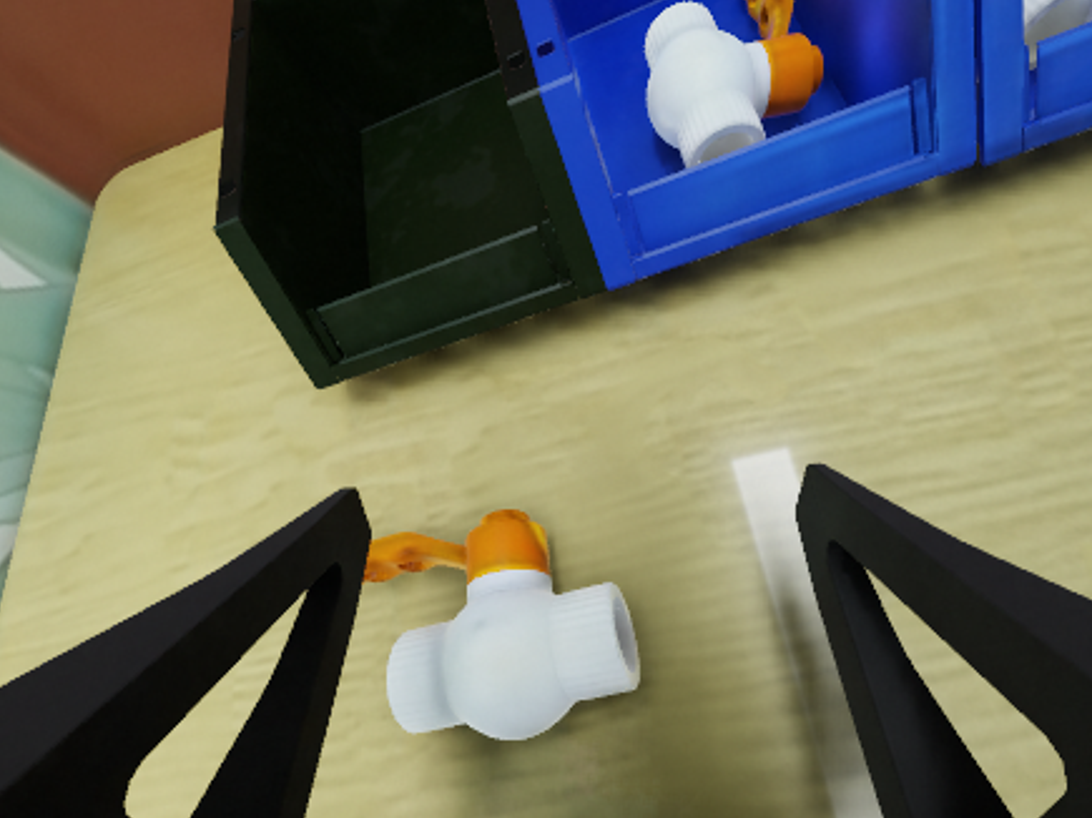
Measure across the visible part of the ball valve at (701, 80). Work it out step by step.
Real span ≈ 7.5 cm
Opposite edges: (650, 121), (793, 7)
Apparent span = √((793 − 650)² + (121 − 7)²) = 183 px
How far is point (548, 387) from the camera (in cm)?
22.1
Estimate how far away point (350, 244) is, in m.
0.259
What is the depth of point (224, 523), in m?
0.245
